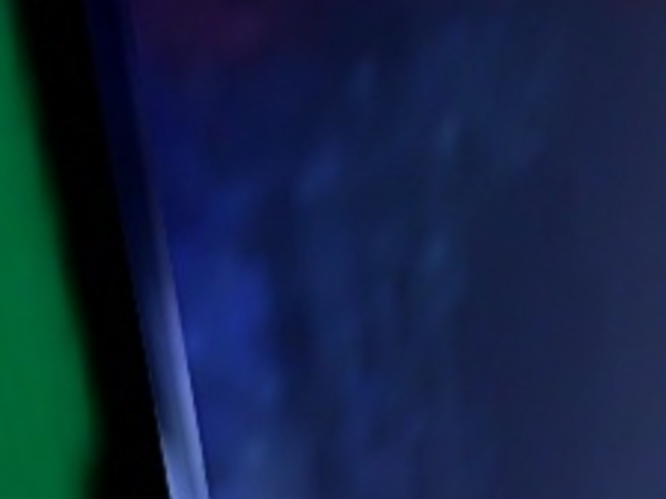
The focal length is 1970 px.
Along the camera's viewing axis, the spot at pixel (658, 155) is 30.6 centimeters out.
The vector from the spot at pixel (527, 452) to the spot at pixel (631, 289) has a length of 3.3 centimeters.
The segment joining the spot at pixel (390, 250) and the spot at pixel (605, 135) has a length of 5.3 centimeters.
Comparing how far the spot at pixel (527, 452) and the spot at pixel (390, 250) are from the camera, the nearer is the spot at pixel (390, 250).
Of the spot at pixel (631, 289) and the spot at pixel (438, 274), the one nearer the lens is the spot at pixel (438, 274).
The spot at pixel (605, 135) appears at a camera distance of 29.0 centimeters.
The estimated depth of the spot at pixel (111, 408) from the camera is 25.1 centimeters.
Between the spot at pixel (111, 408) and the spot at pixel (438, 274), the distance is 4.7 centimeters.
